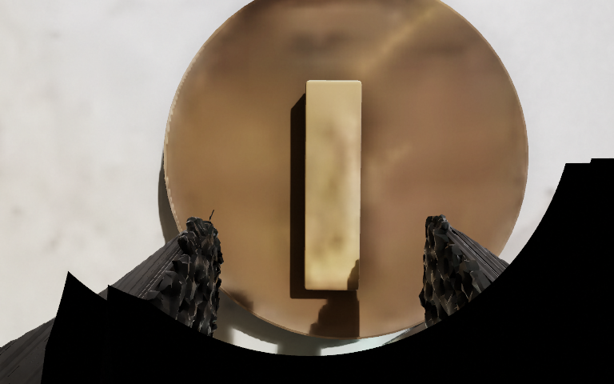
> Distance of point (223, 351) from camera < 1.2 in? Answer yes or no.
yes
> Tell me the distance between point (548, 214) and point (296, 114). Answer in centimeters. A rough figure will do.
about 14 cm
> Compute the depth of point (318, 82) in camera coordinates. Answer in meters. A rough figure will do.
about 0.14 m
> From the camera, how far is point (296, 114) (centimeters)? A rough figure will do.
about 15 cm
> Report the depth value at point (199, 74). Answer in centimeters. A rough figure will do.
about 15 cm
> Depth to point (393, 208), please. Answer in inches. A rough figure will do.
about 6 in
